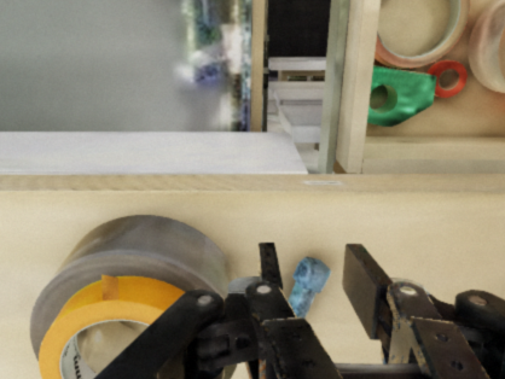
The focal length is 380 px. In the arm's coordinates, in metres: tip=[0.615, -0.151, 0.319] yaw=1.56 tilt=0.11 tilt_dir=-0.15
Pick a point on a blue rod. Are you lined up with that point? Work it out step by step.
Blue rod: at (301, 297)
Where the gripper would land: (263, 116)
Error right in the image ≈ 0.013 m
Error up in the image ≈ -0.073 m
Image right, in the arm's axes = (cos(yaw), sin(yaw)) = (cos(1.56), sin(1.56)) = (0.011, 1.000)
Image up, in the arm's axes = (-sin(yaw), cos(yaw)) = (-1.000, 0.011)
Move = error right × image right + error up × image up = 0.013 × (0.011, 1.000) + (-0.073) × (-1.000, 0.011) = (0.073, 0.012) m
Target = tip + move = (0.615, -0.151) + (0.073, 0.012) = (0.688, -0.139) m
Distance to move = √(0.073² + 0.012²) = 0.074 m
Lined up (within 0.02 m)? 0.074 ≥ 0.02, so no
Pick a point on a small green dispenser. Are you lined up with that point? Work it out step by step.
Small green dispenser: at (417, 88)
Where the gripper would land: (263, 116)
Error right in the image ≈ 0.131 m
Error up in the image ≈ 0.050 m
Image right, in the arm's axes = (cos(yaw), sin(yaw)) = (cos(1.56), sin(1.56)) = (0.011, 1.000)
Image up, in the arm's axes = (-sin(yaw), cos(yaw)) = (-1.000, 0.011)
Move = error right × image right + error up × image up = 0.131 × (0.011, 1.000) + 0.050 × (-1.000, 0.011) = (-0.049, 0.132) m
Target = tip + move = (0.615, -0.151) + (-0.049, 0.132) = (0.566, -0.019) m
Distance to move = √((-0.049)² + 0.132²) = 0.141 m
Lined up (within 0.02 m)? 0.141 ≥ 0.02, so no
